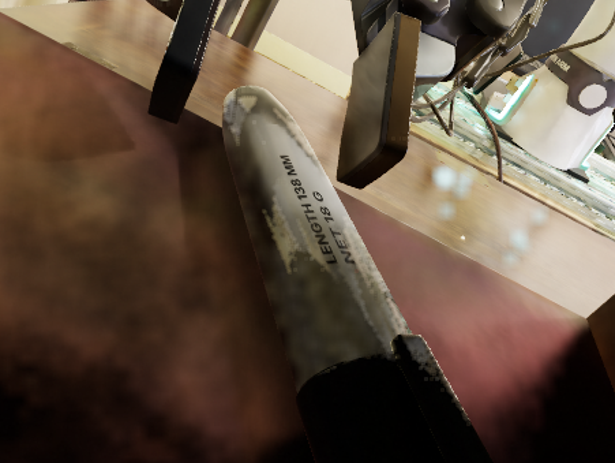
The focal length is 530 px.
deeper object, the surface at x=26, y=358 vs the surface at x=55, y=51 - The surface at x=55, y=51
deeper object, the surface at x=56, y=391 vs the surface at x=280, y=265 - The surface at x=280, y=265
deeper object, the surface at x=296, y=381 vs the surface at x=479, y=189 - The surface at x=479, y=189
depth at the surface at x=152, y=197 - 0.107 m
